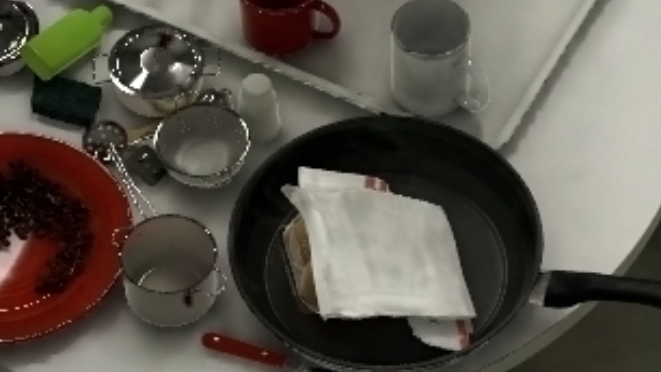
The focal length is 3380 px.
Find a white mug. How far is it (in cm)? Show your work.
Pixel: (430, 68)
Opposite edges: (391, 56), (470, 56)
Size in the image = 470 - 391 = 79 px
Actual size: about 8.1 cm
Depth = focal length * actual size / size in the image = 3380 * 8.1 / 79 = 346.6 cm
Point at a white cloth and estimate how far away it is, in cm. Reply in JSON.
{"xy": [392, 238], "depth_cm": 330.7}
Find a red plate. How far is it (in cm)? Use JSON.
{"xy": [24, 258], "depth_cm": 335.3}
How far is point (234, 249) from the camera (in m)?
3.317
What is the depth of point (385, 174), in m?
3.442
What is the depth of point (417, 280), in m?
3.292
